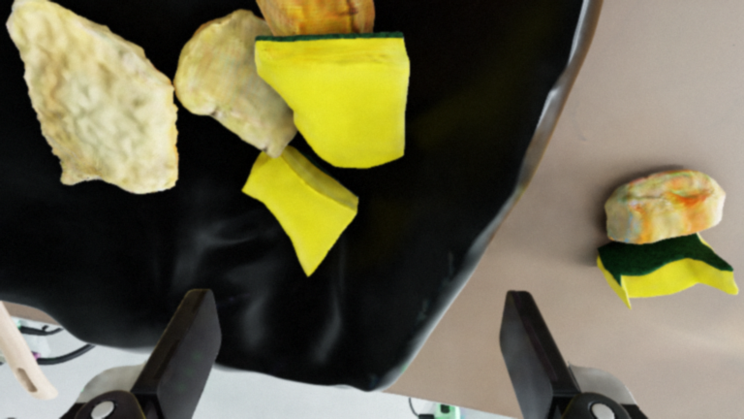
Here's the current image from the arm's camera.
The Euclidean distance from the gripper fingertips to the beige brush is 361 millimeters.
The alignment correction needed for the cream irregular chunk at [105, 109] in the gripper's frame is 104 millimeters to the left and 44 millimeters up.
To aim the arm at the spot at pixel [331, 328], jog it 21 millimeters to the left and 102 millimeters down.
